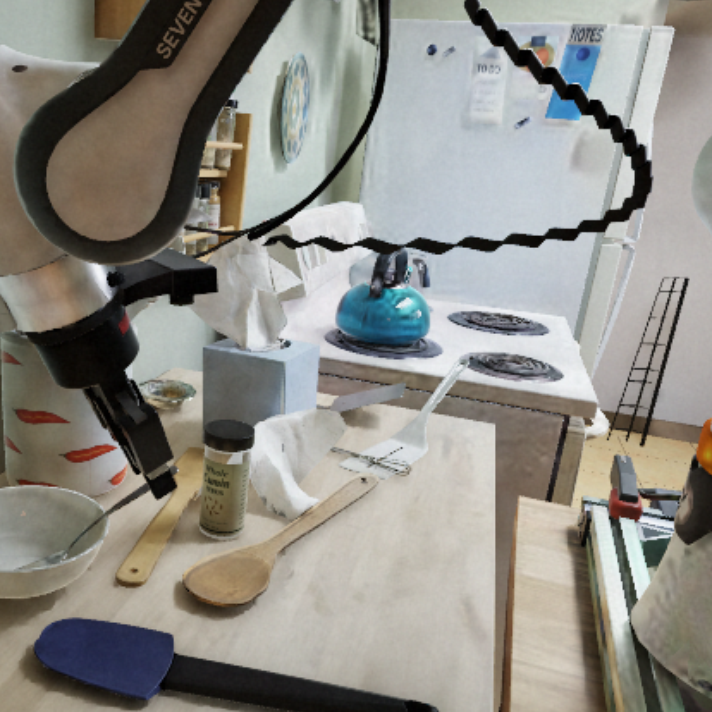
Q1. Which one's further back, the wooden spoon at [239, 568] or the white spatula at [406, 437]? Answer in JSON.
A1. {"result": "white spatula"}

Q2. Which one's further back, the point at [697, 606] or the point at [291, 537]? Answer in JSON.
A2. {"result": "point at [291, 537]"}

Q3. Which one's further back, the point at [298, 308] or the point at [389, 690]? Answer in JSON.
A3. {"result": "point at [298, 308]"}

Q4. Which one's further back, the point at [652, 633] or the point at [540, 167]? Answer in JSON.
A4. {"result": "point at [540, 167]"}

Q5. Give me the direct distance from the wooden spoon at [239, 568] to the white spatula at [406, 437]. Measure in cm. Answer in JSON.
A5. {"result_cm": 41.4}

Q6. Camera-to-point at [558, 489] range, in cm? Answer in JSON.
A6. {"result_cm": 135.6}

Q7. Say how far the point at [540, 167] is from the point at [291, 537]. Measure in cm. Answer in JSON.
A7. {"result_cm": 158.3}

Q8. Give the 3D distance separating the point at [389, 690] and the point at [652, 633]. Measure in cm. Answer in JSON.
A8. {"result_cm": 19.5}

